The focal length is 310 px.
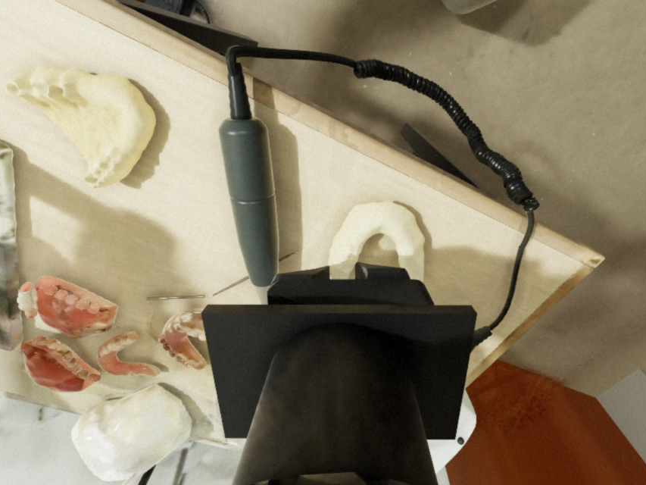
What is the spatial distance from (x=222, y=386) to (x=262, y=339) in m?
0.030

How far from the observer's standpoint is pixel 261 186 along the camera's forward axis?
17.7 cm

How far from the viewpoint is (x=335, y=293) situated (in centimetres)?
13.2

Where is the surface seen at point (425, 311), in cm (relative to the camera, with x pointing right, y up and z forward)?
(3.9, -2.6, 11.1)

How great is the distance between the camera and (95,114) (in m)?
0.181

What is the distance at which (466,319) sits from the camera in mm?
109

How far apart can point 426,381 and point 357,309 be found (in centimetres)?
4.3

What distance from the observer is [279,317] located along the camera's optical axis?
4.53 inches

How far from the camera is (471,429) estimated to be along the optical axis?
0.228 m

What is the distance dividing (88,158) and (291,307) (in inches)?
6.54

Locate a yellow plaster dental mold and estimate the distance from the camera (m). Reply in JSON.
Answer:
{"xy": [115, 108], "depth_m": 0.175}

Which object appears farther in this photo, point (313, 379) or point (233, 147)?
point (233, 147)

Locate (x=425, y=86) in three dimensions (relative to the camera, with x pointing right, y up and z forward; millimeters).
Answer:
(88, 132, 253)

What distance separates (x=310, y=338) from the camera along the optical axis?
4.28 inches

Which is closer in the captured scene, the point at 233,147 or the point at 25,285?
the point at 233,147

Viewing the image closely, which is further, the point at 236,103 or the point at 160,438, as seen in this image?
the point at 160,438

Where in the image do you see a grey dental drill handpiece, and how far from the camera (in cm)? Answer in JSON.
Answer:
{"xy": [244, 161], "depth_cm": 16.7}

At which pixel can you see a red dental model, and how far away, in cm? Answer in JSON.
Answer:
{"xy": [48, 359], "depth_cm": 26.5}

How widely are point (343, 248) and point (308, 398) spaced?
4.91 inches

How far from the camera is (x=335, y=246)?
20.9 centimetres
